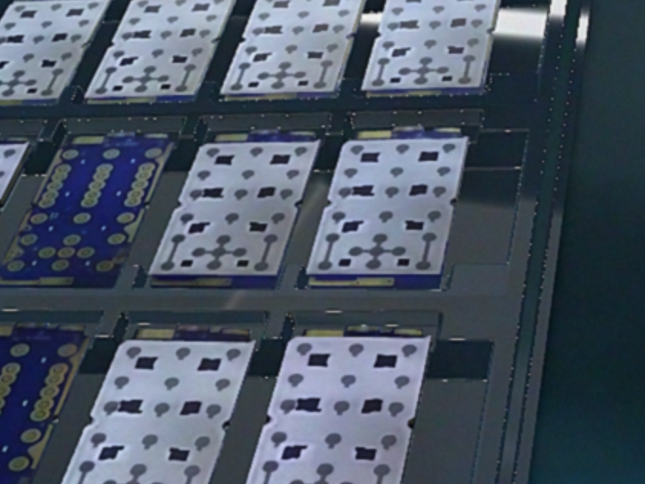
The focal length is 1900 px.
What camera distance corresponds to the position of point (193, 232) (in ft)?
2.111

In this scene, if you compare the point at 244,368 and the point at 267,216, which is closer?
the point at 244,368

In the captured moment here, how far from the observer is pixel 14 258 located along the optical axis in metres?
0.646

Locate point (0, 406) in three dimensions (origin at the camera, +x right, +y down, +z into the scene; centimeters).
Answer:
(-9.9, 5.1, 58.2)

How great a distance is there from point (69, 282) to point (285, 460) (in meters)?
0.125

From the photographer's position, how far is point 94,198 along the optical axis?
66.9cm

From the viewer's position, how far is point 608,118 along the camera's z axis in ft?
2.253

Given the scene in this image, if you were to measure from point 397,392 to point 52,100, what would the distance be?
0.233m

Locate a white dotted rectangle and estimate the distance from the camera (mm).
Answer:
(153, 377), 583 mm

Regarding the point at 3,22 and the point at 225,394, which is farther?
the point at 3,22

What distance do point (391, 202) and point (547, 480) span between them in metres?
0.134

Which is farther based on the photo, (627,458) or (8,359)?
(8,359)

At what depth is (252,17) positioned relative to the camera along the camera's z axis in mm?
759

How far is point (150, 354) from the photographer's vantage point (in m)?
0.592

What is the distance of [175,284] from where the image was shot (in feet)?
2.038

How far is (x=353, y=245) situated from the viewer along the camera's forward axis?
62.4 centimetres

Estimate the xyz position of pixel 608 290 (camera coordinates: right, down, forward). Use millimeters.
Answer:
(91, 15, 607)

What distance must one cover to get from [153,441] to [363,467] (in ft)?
0.216
